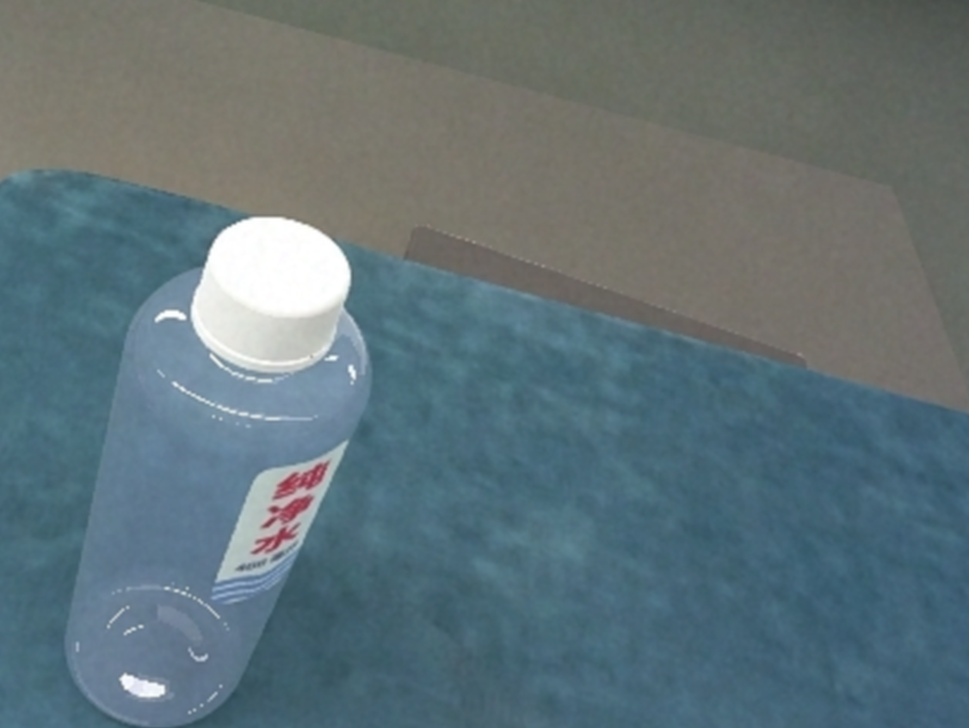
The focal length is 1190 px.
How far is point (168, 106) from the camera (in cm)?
195.0
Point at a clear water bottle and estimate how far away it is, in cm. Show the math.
Position in the image: (218, 543)
Opposite edges: (98, 476), (305, 536)
Size in the image = √((305 − 98)² + (536 − 476)²) = 216 px
Real size ≈ 5.3 cm
Depth = focal length × real size / size in the image = 1190 × 5.3 / 216 = 29.2 cm
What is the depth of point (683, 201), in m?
2.092
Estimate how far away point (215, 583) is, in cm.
29.3
